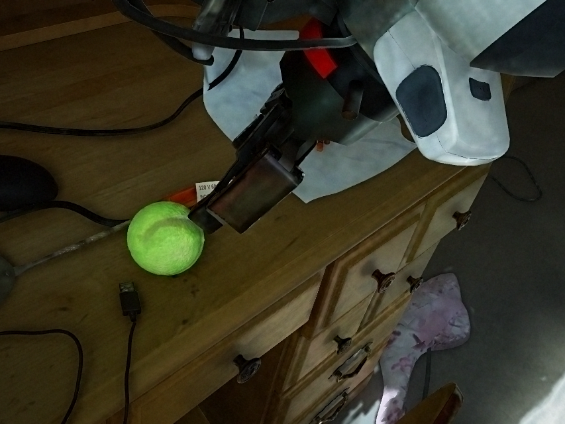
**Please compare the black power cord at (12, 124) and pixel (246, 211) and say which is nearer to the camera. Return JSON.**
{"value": "pixel (246, 211)"}

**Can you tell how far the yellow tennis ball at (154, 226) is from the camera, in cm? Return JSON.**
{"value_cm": 45.4}

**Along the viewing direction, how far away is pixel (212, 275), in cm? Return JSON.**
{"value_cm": 50.5}

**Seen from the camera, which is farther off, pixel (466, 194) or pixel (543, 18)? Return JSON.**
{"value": "pixel (466, 194)"}

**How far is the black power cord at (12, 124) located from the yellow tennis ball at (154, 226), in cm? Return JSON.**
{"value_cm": 24.3}

